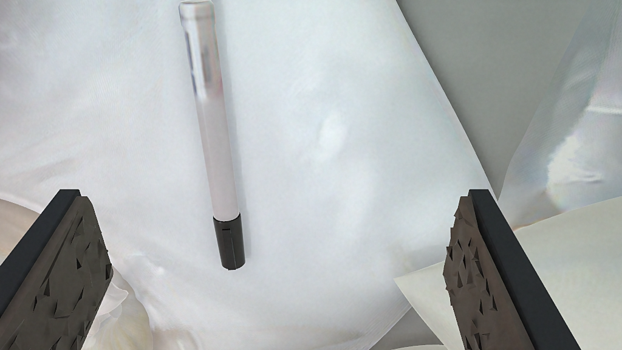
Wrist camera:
What's the distance between the marker pen seen at (203, 11) and the point at (611, 338)?
24.7 centimeters

Camera distance of the black marker cap seen at (226, 248)?
27.8 centimeters

Find out if the point at (164, 67) is farther than 10 centimeters from the camera
Return a boolean.
true

Judging from the image, how far is the point at (164, 67) from the point at (421, 294)?
18.4 centimeters

